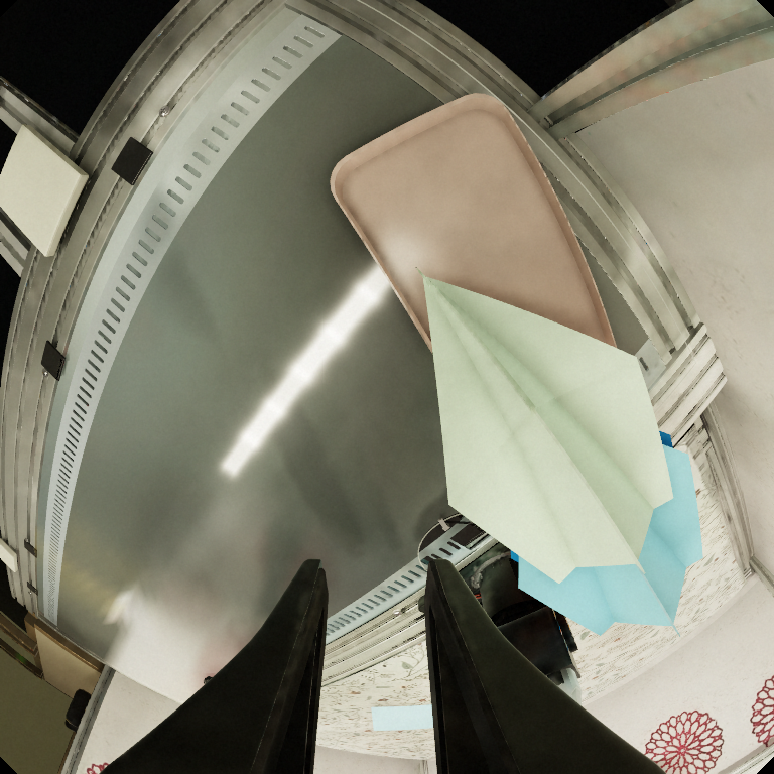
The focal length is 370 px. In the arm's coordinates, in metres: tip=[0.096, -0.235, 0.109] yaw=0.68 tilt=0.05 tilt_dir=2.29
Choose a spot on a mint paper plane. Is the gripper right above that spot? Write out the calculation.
Mint paper plane: at (524, 430)
Going straight down, the gripper lands at: (376, 364)
Offset right in the picture ≈ 0.079 m
Offset up in the picture ≈ -0.006 m
Picture right, in the arm's axes = (cos(yaw), sin(yaw)) = (cos(0.68), sin(0.68)) = (0.778, 0.629)
Picture up, in the arm's axes = (-sin(yaw), cos(yaw)) = (-0.629, 0.778)
Move = offset right * picture right + offset up * picture up = 0.079 * (0.778, 0.629) + (-0.006) * (-0.629, 0.778) = (0.065, 0.045) m
Target = tip + move = (0.096, -0.235) + (0.065, 0.045) = (0.161, -0.190) m
Length of the move = sqrt(0.065^2 + 0.045^2) = 0.079 m
Lined up (within 0.02 m)? 0.079 >= 0.02, so no
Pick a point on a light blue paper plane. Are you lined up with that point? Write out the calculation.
Light blue paper plane: at (613, 590)
Going straight down, the gripper lands at: (376, 364)
Offset right in the picture ≈ 0.163 m
Offset up in the picture ≈ -0.113 m
Picture right, in the arm's axes = (cos(yaw), sin(yaw)) = (cos(0.68), sin(0.68)) = (0.778, 0.629)
Picture up, in the arm's axes = (-sin(yaw), cos(yaw)) = (-0.629, 0.778)
Move = offset right * picture right + offset up * picture up = 0.163 * (0.778, 0.629) + (-0.113) * (-0.629, 0.778) = (0.198, 0.015) m
Target = tip + move = (0.096, -0.235) + (0.198, 0.015) = (0.294, -0.220) m
Length of the move = sqrt(0.198^2 + 0.015^2) = 0.199 m
Lined up (within 0.02 m)? 0.199 >= 0.02, so no
